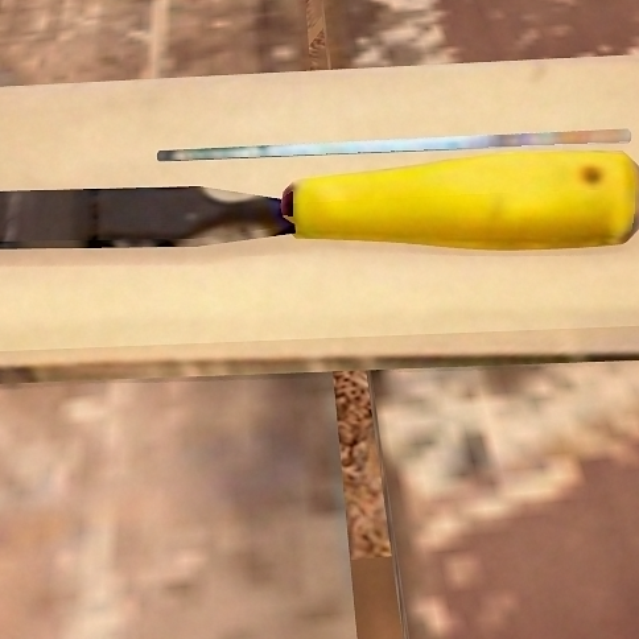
> Depth to the thin steel scribe at pixel column 431, row 145, please. (Unit: millimetres) Leave out the unit.
391
> Next: point column 115, row 137 or the yellow-handled chisel at pixel column 379, row 203, which is closer to the camera?
yellow-handled chisel at pixel column 379, row 203
> Estimate, in the real 3D scene, the distance from point column 421, row 173 to the yellow-handled chisel at pixel column 379, row 203. (Unit: millimetres) Leave out the unit.
18
